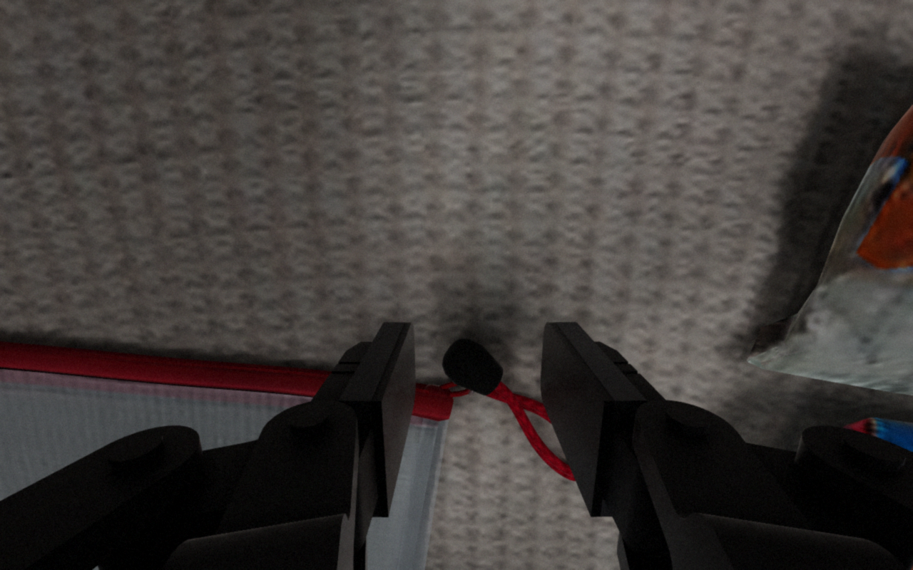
Compute the displacement from the fingertips to point <14, 402> in the end-effector frame. Answer in inches. Use a full sentence. The gripper-frame move from the fingertips to point <14, 402> is 5 in left, 1 in down and 1 in forward.
Operator question: how far should I jog the arm left/right and up/down to center on point <831, 284>, in inches? Use a full sentence. Centering the claw on point <831, 284> means moving it 4 in right and 1 in up.
Camera distance of point <831, 284>, in inches? Use a full sentence. The distance between the lens and point <831, 284> is 4 in.
How close are the fingertips to point <757, 343>, distance-wise, in inches? Use a full sentence. Point <757, 343> lies roughly 3 in from the fingertips.
